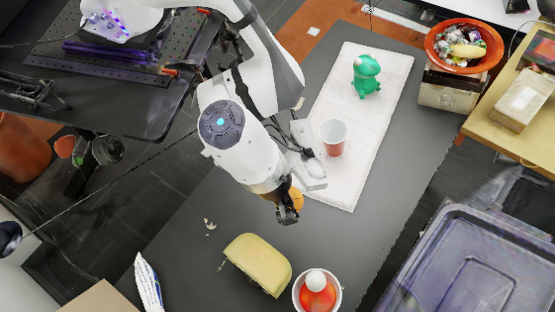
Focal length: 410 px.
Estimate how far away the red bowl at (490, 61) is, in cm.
91.3
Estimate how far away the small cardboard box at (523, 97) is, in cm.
106.0
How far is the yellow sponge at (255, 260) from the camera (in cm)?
88.4
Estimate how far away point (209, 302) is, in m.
0.916
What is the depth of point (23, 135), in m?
1.926
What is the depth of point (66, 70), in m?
1.078
